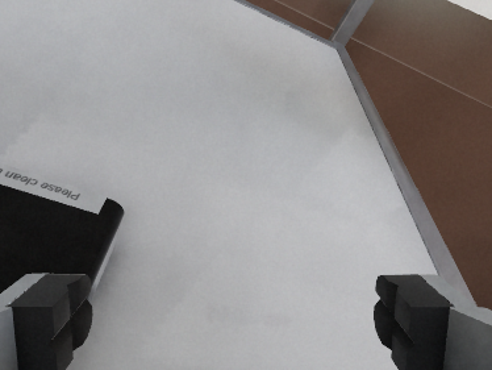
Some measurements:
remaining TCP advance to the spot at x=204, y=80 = 320 mm
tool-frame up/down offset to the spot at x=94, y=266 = 20 mm down
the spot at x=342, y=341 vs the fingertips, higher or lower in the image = Lower
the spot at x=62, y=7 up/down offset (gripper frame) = 171 mm up
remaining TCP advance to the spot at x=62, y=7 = 321 mm
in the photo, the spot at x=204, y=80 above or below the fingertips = Above
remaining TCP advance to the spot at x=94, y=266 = 58 mm
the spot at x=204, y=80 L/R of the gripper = Left
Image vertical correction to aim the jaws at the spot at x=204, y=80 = Up
